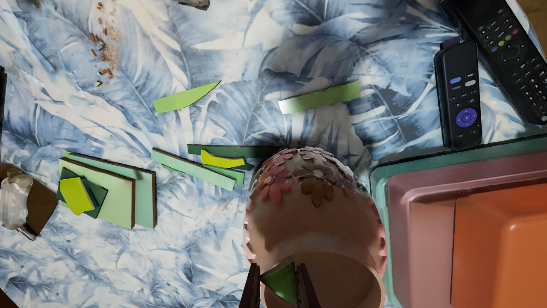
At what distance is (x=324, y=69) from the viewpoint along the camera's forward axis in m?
0.27

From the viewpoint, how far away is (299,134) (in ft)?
0.99

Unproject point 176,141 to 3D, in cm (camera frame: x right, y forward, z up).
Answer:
(-16.2, 32.1, 2.0)

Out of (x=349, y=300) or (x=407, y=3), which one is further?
(x=407, y=3)

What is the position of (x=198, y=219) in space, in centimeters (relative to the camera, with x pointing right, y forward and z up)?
(-14.3, 36.4, -12.3)

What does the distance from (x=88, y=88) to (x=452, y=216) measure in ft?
1.75

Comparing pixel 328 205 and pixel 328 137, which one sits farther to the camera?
pixel 328 137

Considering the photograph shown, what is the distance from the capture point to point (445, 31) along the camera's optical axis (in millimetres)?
250

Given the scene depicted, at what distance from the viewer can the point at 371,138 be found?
0.30 m

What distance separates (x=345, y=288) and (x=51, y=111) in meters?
0.52

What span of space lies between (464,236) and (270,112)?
27.6cm

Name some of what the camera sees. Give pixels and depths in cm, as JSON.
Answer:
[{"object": "large mint tile", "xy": [146, 187], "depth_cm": 33.6}, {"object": "small black remote control", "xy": [463, 111], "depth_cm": 25.7}, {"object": "pink plastic box", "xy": [423, 242], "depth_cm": 23.2}, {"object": "light green tile strip", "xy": [342, 90], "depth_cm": 27.5}, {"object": "large pale green tile", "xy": [118, 209], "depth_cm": 34.2}, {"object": "yellow-green tile", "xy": [82, 203], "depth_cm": 32.9}]

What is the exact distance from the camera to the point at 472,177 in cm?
21.6

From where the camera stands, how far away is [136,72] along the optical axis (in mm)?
292

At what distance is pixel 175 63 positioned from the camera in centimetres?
28.4

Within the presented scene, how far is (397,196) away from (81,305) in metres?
0.72

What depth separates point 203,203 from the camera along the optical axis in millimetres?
353

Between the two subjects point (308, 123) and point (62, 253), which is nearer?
point (308, 123)
